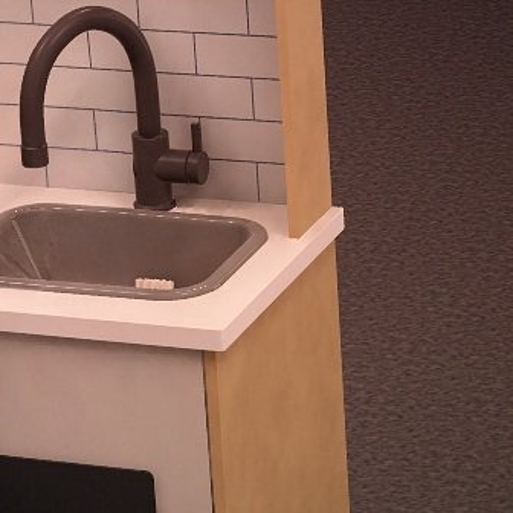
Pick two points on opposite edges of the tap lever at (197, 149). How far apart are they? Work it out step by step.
Actual size ≈ 5.3 cm
Edge pixels: (197, 122), (197, 184)
Apparent size = 184 - 122 = 62 px
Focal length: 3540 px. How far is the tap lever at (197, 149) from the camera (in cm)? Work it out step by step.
Depth = focal length · actual size / apparent size = 3540 · 5.3 / 62 = 302.6 cm
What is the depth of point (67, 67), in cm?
302.9
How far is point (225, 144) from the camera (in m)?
2.992
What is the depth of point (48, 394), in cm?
282.9
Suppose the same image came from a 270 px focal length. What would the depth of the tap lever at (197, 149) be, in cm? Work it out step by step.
Depth = focal length · actual size / apparent size = 270 · 5.3 / 62 = 23.1 cm
